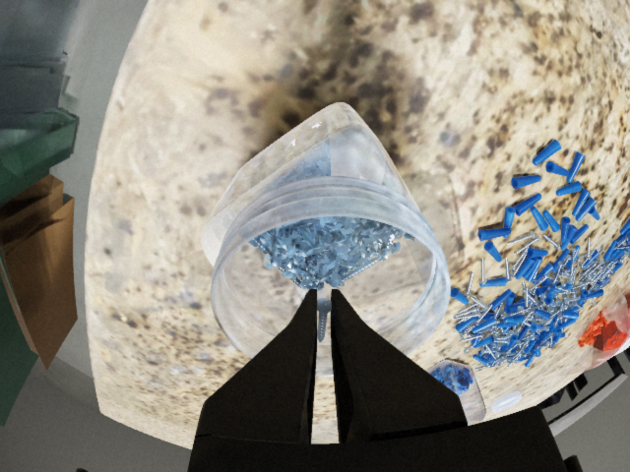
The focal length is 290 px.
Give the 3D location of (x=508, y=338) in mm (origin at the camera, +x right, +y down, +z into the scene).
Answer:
(235, 125, 280)

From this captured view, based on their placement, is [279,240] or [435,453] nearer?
[435,453]

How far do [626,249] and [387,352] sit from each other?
0.42 m

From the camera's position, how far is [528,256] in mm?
217

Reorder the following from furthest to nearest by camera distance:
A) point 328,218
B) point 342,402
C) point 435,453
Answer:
point 328,218 > point 342,402 > point 435,453

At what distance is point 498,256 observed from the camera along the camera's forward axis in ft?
0.70

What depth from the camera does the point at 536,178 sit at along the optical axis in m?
0.17

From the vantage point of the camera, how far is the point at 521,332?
0.28 metres

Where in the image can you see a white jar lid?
[501, 406]

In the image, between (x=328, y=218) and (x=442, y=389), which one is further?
(x=328, y=218)

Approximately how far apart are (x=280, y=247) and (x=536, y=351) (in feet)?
1.33

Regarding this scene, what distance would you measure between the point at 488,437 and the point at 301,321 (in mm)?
61

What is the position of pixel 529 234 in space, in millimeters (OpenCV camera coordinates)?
(188, -1, 205)

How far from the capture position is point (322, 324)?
12.2 centimetres

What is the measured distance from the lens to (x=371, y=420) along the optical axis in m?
0.04

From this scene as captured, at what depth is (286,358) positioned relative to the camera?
64 mm

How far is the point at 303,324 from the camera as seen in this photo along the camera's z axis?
8.3 cm

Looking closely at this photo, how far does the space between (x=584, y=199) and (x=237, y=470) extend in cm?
30.3
